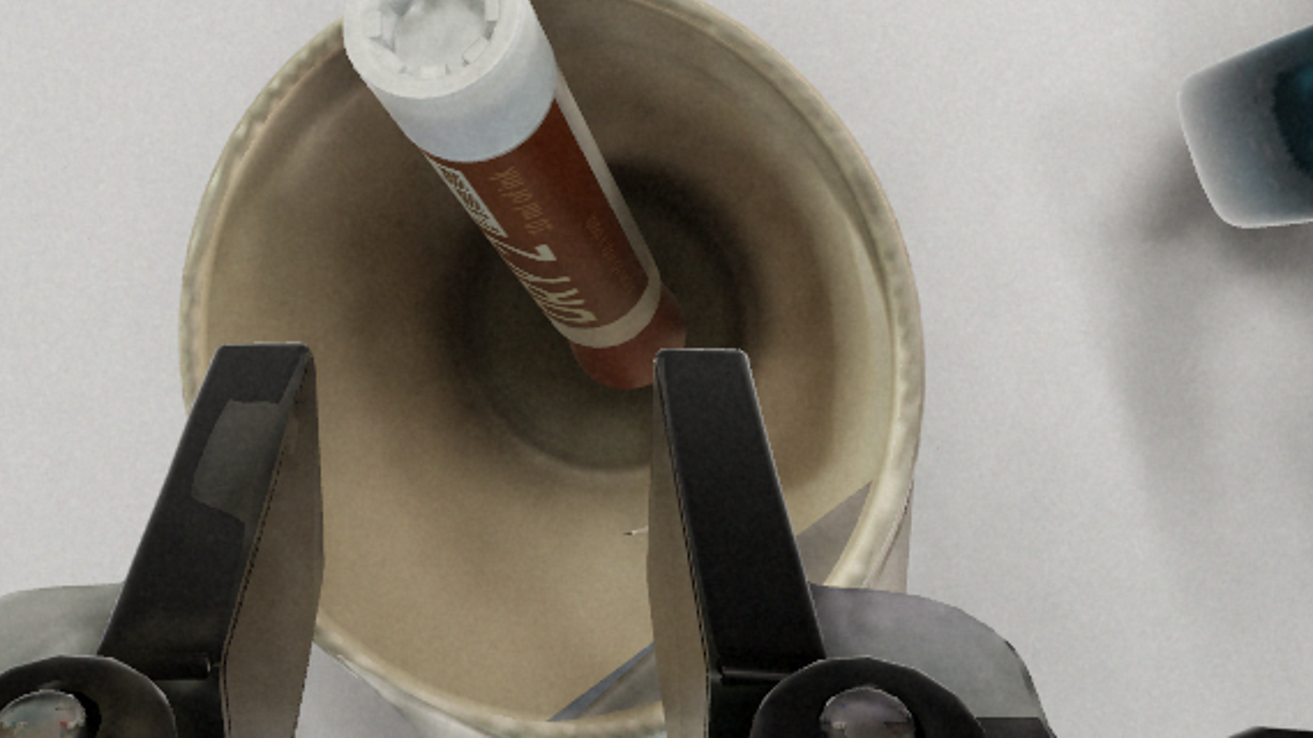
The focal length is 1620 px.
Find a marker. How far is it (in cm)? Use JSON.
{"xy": [451, 68], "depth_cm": 16.2}
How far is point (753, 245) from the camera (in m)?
0.257
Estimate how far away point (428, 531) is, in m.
0.220
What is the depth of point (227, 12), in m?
0.284
